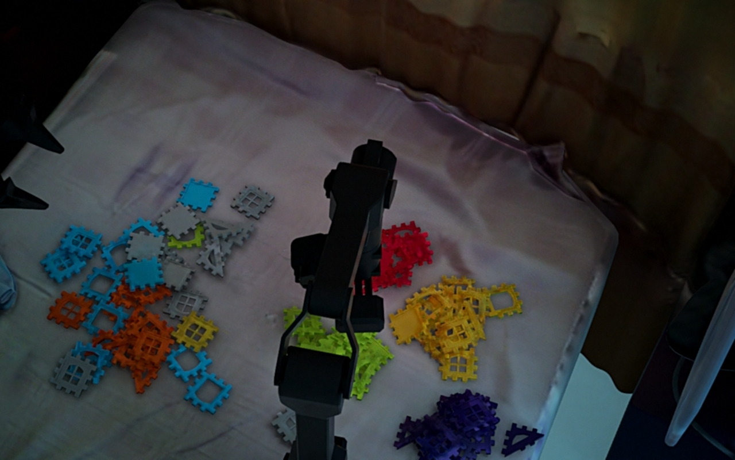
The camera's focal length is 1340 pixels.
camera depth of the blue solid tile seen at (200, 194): 2.0 meters
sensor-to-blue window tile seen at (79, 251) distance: 2.0 meters
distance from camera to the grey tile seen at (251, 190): 2.0 meters
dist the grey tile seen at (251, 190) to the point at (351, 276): 0.6 meters
